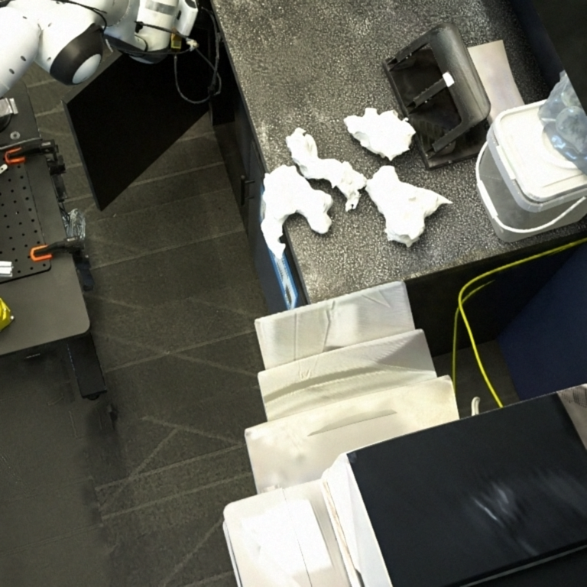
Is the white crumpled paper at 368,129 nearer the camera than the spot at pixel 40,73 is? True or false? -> true
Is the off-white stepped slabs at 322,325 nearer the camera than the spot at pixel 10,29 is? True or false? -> false
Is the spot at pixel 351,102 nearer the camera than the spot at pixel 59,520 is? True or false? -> true
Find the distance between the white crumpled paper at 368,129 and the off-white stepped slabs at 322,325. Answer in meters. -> ~0.42m
